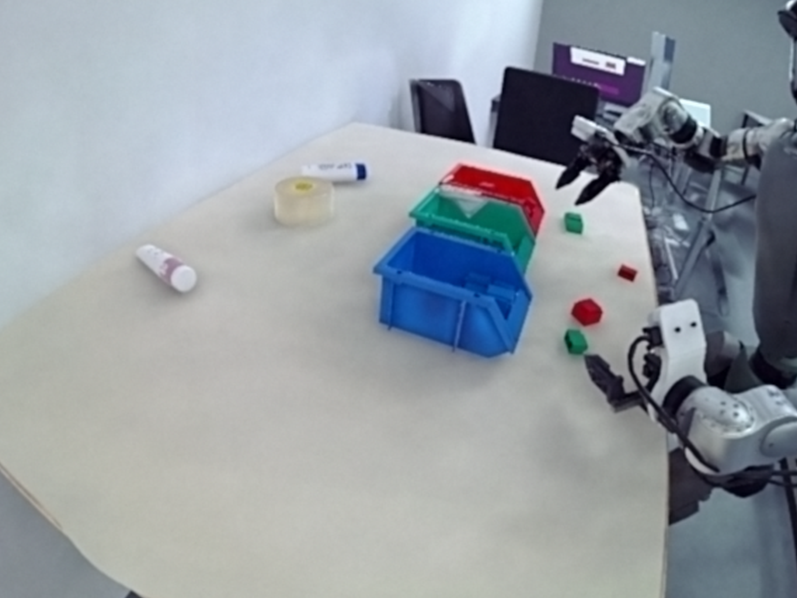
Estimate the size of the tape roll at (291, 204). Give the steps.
Physical size ~ 9.4 cm
Edges: (275, 201), (332, 201)
Size in the image = 332 - 275 = 57 px
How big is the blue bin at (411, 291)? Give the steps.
Physical size ~ 19.2 cm
Edges: (372, 270), (527, 315)
Size in the image = sqrt((527 - 372)**2 + (315 - 270)**2) = 161 px
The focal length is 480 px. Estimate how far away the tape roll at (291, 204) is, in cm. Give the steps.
Distance = focal length * physical size / size in the image = 480 * 9.4 / 57 = 79.2 cm
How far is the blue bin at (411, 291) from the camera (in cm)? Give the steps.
Distance = focal length * physical size / size in the image = 480 * 19.2 / 161 = 57.2 cm
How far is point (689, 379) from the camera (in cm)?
36.6
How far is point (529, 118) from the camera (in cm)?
194.9
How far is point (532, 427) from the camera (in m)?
0.451
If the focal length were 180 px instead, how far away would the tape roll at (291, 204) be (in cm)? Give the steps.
Distance = focal length * physical size / size in the image = 180 * 9.4 / 57 = 29.7 cm
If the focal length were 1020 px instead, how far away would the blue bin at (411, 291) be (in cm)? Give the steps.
Distance = focal length * physical size / size in the image = 1020 * 19.2 / 161 = 121.6 cm
